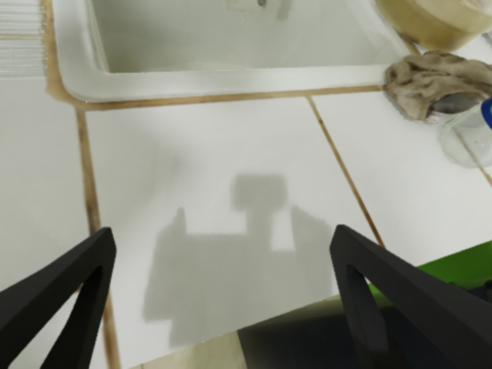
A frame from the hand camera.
the glass tube at (3, 30) less than 9.1 inches from the end effector fingertips
True or false?
=> False
How deep is the clear water bottle relative to the fingertips, in the gripper's pointing direction? [inches]
=> Roughly 8.1 inches.
Find the left/right offset of the clear water bottle relative to the tips of the gripper. [inches]
=> Around 11.3 inches to the right.
Is the point at (301, 78) positioned to the left or right of the gripper in this frame?
=> Right for the point at (301, 78).
How far forward along the gripper's pointing direction does the point at (134, 79) sit relative to the gripper's fingertips? [inches]
=> Around 8.3 inches forward.
How deep is the point at (301, 78) relative to the fingertips, in the gripper's pointing direction? [inches]
=> About 10.8 inches along the axis.
Is the closest approach of the TCP's axis to the point at (134, 79) within 2 inches? True or false?
=> False
